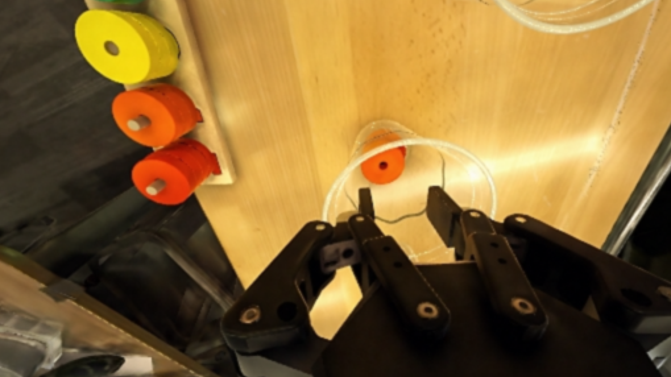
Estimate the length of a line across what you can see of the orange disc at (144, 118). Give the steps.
True span ≈ 3.8 cm
Edges: (127, 136), (166, 97)
Apparent span = sqrt((166 - 127)^2 + (136 - 97)^2) = 55 px
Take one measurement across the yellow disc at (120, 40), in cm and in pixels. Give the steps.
True span ≈ 3.7 cm
Edges: (98, 71), (136, 21)
Apparent span = sqrt((136 - 98)^2 + (71 - 21)^2) = 63 px
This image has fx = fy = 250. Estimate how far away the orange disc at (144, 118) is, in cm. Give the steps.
Distance from the camera = focal length * true span / apparent span = 250 * 3.8 / 55 = 17.3 cm
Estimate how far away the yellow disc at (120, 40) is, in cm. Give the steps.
Distance from the camera = focal length * true span / apparent span = 250 * 3.7 / 63 = 14.7 cm
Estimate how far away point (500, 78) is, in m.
0.202
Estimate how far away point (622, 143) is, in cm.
23.8
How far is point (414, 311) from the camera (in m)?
0.064
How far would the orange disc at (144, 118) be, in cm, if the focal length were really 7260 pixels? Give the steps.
Distance from the camera = focal length * true span / apparent span = 7260 * 3.8 / 55 = 501.6 cm
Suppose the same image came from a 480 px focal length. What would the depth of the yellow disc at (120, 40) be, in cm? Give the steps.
Distance from the camera = focal length * true span / apparent span = 480 * 3.7 / 63 = 28.2 cm
